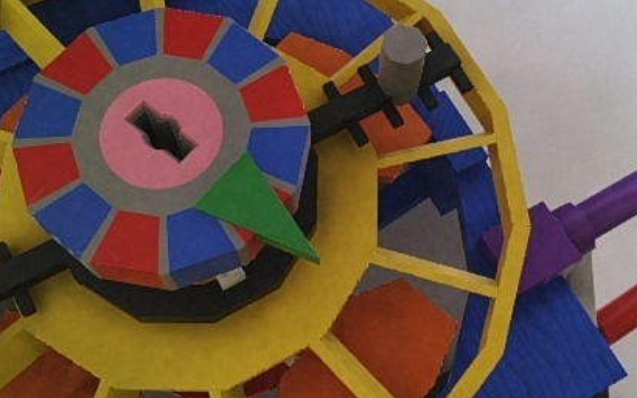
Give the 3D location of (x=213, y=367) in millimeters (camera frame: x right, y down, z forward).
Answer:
(-32, 52, 268)

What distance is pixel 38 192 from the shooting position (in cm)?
23.6

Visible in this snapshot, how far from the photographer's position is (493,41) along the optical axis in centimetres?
57.6

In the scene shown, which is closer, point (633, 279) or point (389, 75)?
point (389, 75)

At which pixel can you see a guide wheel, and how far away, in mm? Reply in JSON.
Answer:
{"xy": [87, 341], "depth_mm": 272}

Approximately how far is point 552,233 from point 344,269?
10.6 cm

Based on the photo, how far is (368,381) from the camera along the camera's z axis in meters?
0.27

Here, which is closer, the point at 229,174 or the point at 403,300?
the point at 229,174

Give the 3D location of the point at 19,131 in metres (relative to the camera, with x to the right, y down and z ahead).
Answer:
(-0.083, -0.019, 0.243)

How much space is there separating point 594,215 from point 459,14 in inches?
10.50

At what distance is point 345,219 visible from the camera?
285 millimetres

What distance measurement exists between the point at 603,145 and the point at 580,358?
0.810ft

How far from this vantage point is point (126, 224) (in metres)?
0.23

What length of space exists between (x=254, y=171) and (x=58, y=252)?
3.06 inches

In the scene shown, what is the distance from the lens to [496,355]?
0.27 metres

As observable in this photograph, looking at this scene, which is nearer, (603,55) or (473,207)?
(473,207)

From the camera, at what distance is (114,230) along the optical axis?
232 millimetres

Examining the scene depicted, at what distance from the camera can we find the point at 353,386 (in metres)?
0.27

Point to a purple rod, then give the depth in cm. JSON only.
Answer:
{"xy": [609, 213], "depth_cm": 35.3}
